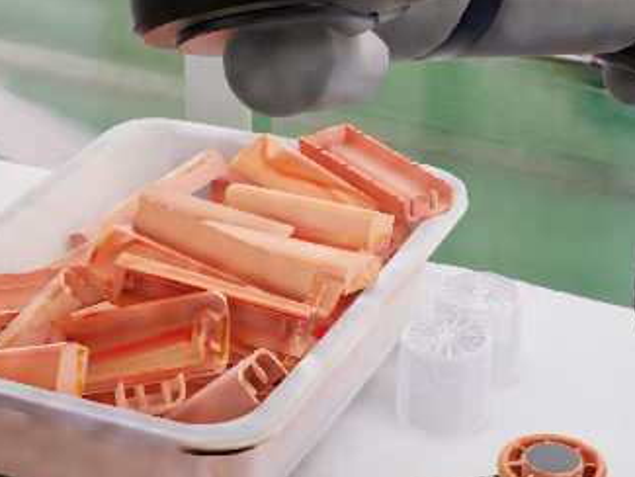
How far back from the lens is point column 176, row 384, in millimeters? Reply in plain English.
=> The camera sees point column 176, row 384 at a depth of 1042 millimeters.
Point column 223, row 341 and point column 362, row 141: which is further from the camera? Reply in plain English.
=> Of point column 223, row 341 and point column 362, row 141, the one farther from the camera is point column 362, row 141.
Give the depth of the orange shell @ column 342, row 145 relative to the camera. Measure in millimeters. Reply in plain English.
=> The camera is separated from the orange shell @ column 342, row 145 by 1280 millimeters.
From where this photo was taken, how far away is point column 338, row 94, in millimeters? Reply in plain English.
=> From the look of it, point column 338, row 94 is 608 millimeters from the camera.
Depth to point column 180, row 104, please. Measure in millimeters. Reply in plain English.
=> The photo places point column 180, row 104 at a depth of 1594 millimeters.
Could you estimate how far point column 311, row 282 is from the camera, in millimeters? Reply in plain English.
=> From the lens, point column 311, row 282 is about 1052 millimeters away.
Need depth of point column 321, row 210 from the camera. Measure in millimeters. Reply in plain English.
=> From the lens, point column 321, row 210 is about 1171 millimeters away.
